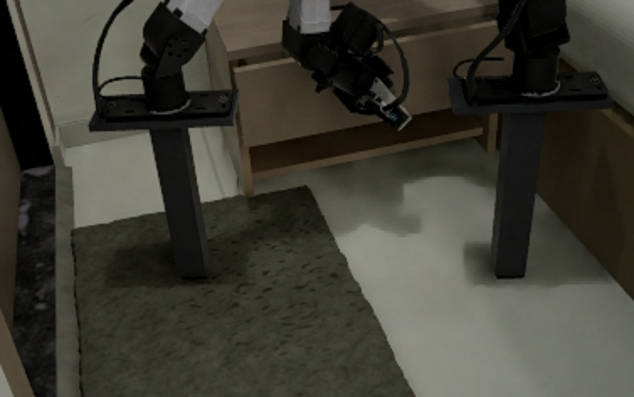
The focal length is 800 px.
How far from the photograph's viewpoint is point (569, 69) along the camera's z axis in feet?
4.696

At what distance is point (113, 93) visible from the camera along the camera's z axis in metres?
1.816

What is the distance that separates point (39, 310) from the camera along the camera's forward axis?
1366 mm

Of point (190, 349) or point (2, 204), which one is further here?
point (2, 204)

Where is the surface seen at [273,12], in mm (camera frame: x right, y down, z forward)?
(-84, -356, 1534)

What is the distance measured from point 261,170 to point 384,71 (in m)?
0.374

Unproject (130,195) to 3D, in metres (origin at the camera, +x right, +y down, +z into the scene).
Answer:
(-0.394, -0.005, 1.674)

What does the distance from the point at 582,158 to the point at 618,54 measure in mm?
217

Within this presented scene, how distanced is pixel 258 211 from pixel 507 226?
48.8cm

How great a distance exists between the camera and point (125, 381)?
123.2 centimetres

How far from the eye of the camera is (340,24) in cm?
129.9

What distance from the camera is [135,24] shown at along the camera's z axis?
5.709ft

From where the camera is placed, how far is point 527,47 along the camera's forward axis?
3.747 feet

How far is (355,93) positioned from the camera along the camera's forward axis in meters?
1.381

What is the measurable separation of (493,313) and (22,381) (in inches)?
29.58

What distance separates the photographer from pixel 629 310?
1.328 meters

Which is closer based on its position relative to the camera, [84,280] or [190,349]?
[190,349]

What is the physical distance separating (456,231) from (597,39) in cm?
42.6

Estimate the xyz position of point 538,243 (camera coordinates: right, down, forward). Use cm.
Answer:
(39.9, 8.0, 147.6)

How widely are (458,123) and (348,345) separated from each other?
65.7 cm
